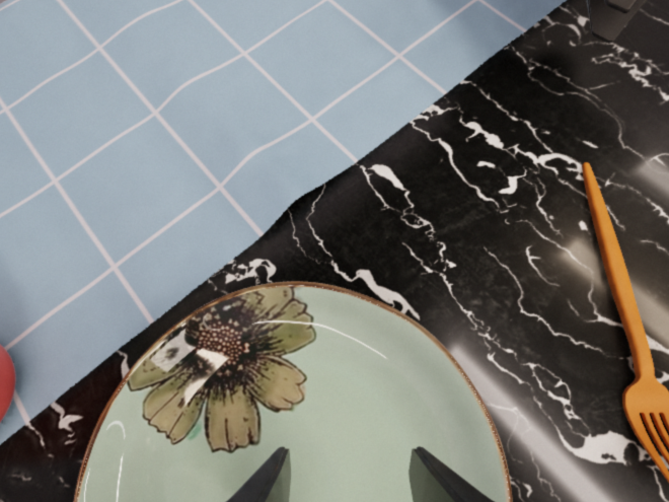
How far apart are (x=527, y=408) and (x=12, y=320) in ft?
0.985

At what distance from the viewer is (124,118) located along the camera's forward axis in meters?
0.305

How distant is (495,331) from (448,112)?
0.150 metres

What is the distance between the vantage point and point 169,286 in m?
0.260

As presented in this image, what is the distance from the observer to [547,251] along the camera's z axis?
0.256 m

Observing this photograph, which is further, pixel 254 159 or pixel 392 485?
pixel 254 159

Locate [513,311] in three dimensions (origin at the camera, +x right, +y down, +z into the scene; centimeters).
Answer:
(10.2, 3.4, 24.5)

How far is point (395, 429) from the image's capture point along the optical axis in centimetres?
22.0

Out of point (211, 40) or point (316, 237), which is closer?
point (316, 237)

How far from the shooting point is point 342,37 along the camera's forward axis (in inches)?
12.59

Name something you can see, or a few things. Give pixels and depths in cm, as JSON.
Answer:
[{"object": "orange fork", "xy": [641, 390], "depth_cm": 22.4}]

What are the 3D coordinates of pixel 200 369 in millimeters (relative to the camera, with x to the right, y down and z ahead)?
(-72, 64, 232)

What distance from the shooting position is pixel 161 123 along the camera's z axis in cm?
30.2

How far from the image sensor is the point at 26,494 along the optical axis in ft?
0.745

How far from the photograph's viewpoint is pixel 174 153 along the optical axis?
0.293 m

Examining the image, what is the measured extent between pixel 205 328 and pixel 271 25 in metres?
0.238

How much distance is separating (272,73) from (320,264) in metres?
0.152

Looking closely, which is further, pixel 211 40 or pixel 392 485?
pixel 211 40
